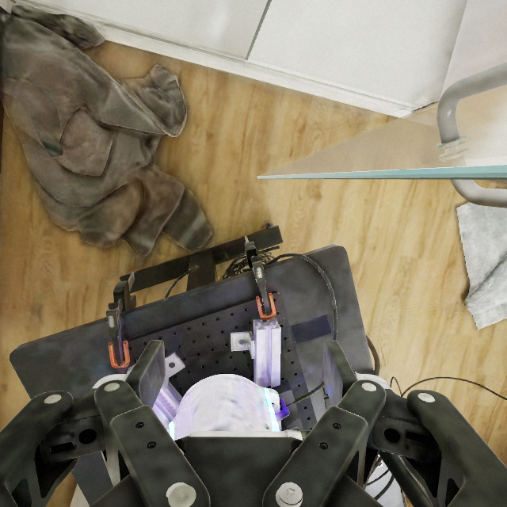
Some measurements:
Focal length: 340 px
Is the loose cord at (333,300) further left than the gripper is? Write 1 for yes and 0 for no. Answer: 0
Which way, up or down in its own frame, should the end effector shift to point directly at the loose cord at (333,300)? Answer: down
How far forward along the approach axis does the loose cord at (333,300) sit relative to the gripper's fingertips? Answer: roughly 38.1 centimeters
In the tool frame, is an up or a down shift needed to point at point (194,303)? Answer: down
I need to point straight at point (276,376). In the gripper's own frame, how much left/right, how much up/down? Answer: 4.4 centimeters to the right and 23.5 centimeters down
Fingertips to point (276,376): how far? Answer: roughly 41.9 centimeters
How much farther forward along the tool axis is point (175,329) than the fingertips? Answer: roughly 36.4 centimeters
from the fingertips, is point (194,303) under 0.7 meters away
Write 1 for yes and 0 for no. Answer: 1
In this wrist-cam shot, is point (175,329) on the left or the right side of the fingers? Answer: left
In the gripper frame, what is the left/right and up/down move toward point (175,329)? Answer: 12.7 centimeters to the left and 15.8 centimeters down
